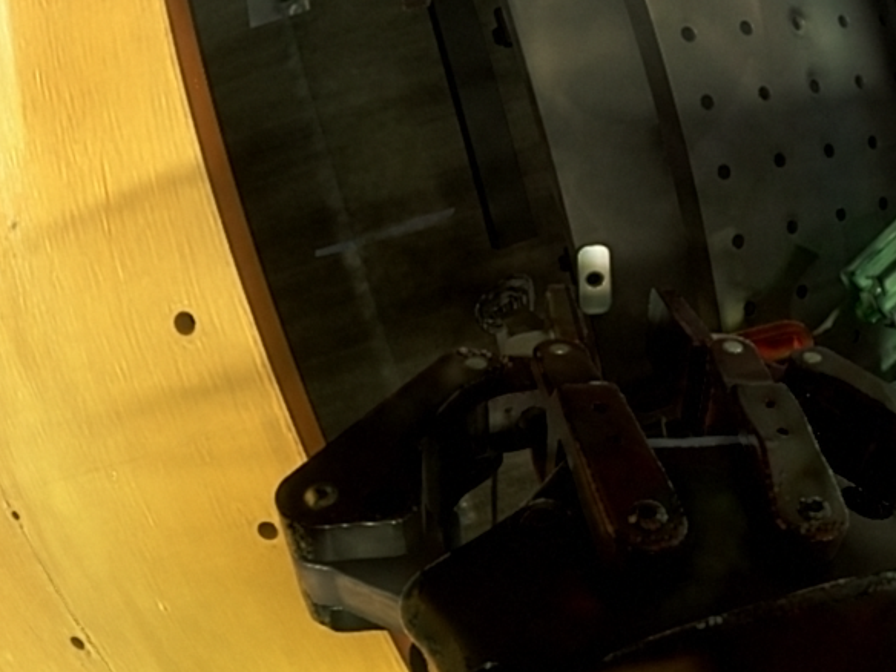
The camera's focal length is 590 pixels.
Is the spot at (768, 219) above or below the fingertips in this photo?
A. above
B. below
A
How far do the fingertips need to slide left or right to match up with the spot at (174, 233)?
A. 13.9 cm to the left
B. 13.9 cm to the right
A
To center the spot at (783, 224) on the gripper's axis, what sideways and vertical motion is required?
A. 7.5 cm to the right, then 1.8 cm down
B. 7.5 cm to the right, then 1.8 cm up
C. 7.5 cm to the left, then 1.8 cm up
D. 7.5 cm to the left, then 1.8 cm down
B
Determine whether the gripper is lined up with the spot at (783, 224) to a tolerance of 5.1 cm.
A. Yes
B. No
B
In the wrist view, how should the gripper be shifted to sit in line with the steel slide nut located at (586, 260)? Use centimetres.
0.1 cm to the left, then 0.3 cm up
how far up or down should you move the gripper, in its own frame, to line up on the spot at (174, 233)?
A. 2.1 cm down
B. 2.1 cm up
B
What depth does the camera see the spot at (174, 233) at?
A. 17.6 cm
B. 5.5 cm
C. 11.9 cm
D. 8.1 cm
A
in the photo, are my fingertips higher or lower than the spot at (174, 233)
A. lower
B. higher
A
